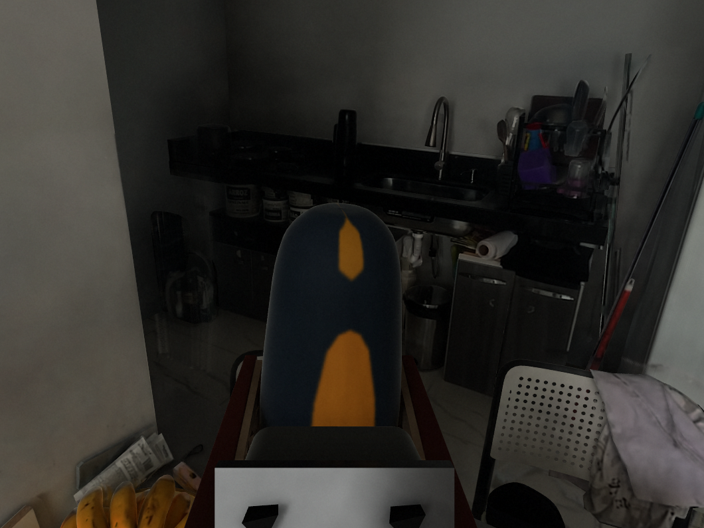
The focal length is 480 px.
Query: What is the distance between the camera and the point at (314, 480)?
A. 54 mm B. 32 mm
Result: A
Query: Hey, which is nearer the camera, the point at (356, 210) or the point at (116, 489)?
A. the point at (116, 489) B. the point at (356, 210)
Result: B
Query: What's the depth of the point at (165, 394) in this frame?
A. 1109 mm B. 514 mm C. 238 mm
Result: A
